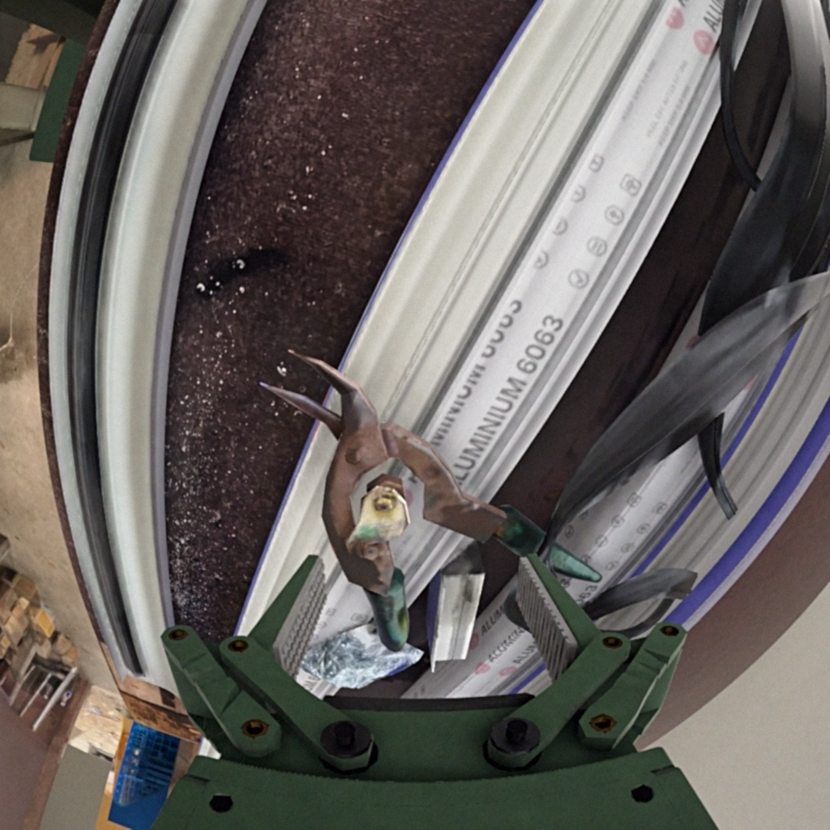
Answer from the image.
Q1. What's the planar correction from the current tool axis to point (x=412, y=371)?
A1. left: 5 mm, up: 91 mm

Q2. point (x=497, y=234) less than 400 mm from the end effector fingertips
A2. yes

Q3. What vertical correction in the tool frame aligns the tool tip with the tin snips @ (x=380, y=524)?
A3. up: 19 mm

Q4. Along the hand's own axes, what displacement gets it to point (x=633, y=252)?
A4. right: 107 mm, up: 153 mm, forward: 8 mm

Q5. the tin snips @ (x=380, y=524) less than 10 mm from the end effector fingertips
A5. no

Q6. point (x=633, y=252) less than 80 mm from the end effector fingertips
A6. no

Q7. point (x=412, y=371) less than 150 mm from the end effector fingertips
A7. yes

